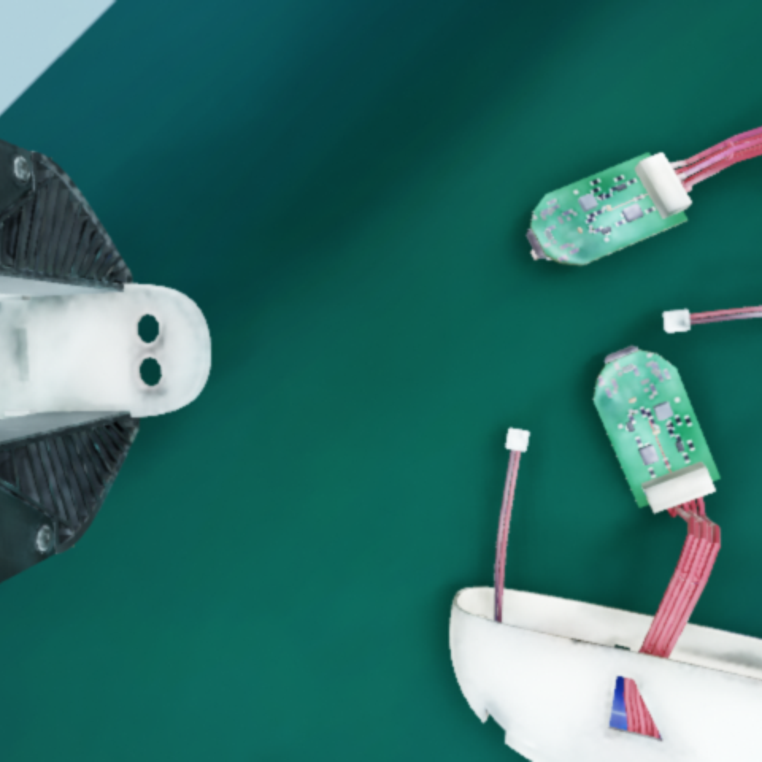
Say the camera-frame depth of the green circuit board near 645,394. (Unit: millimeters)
about 200 mm
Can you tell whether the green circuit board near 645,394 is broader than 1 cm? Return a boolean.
true
